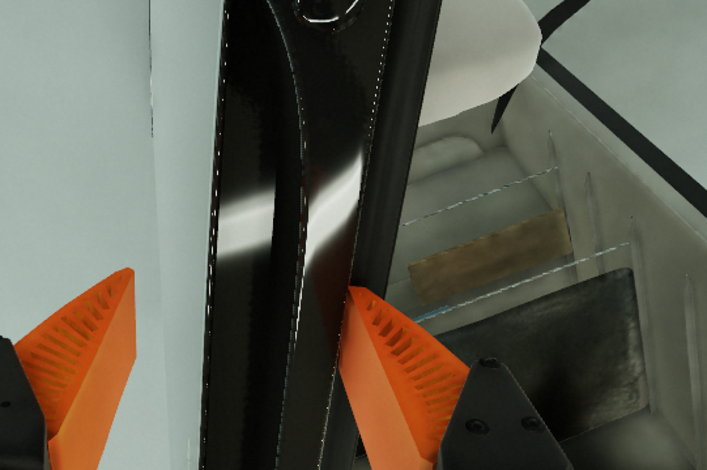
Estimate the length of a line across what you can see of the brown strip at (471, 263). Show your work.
Real size ≈ 18.6 cm
Endpoints: (414, 284), (567, 229)
Size in the image = √((567 − 414)² + (284 − 229)²) = 163 px
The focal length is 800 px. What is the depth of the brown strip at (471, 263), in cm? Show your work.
Distance from the camera = focal length × real size / size in the image = 800 × 18.6 / 163 = 91.3 cm
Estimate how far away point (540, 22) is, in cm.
89.9
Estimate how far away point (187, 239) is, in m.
0.29
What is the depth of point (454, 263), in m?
0.93
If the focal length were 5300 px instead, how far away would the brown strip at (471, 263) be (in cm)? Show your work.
Distance from the camera = focal length × real size / size in the image = 5300 × 18.6 / 163 = 604.8 cm
